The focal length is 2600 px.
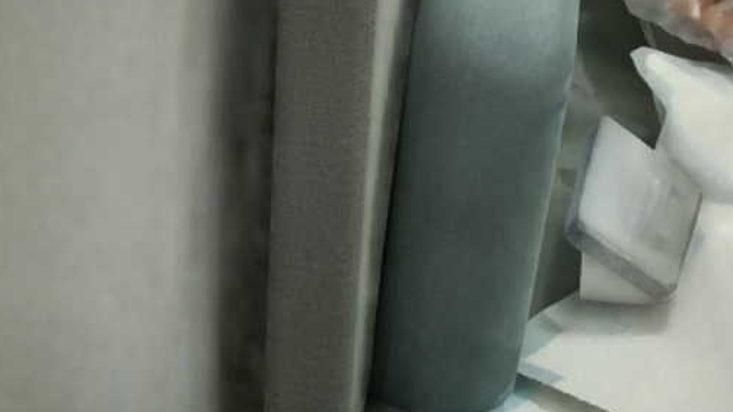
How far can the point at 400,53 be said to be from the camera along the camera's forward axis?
170.4 centimetres

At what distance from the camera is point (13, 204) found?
0.904m

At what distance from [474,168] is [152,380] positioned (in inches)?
13.20

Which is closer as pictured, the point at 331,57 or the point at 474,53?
the point at 331,57

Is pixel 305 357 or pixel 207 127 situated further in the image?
pixel 305 357

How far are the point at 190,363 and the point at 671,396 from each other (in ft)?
1.246

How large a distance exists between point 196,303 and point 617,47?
652mm

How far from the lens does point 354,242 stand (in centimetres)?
150.4

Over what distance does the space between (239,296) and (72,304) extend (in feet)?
2.024

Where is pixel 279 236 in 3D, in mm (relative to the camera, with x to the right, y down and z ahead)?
(-51, 18, 1506)

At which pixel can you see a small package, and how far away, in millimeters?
(639, 189), 1769 millimeters

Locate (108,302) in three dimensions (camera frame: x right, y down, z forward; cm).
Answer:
(-11.2, 4.2, 113.4)

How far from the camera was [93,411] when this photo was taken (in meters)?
1.127

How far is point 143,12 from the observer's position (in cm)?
114.4

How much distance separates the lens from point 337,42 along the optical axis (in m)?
1.409

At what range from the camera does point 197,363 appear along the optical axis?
1476mm

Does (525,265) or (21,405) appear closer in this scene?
(21,405)

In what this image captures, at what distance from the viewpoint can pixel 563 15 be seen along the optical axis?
1.543m
